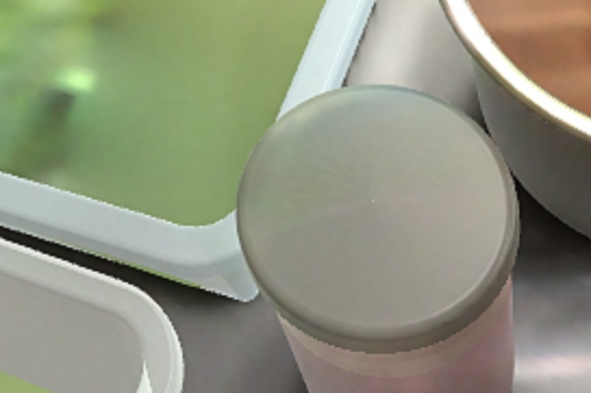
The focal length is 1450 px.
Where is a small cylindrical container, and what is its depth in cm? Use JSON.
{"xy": [366, 255], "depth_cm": 32.7}
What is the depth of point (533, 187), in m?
0.43
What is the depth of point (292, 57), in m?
0.46
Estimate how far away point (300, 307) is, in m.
0.32
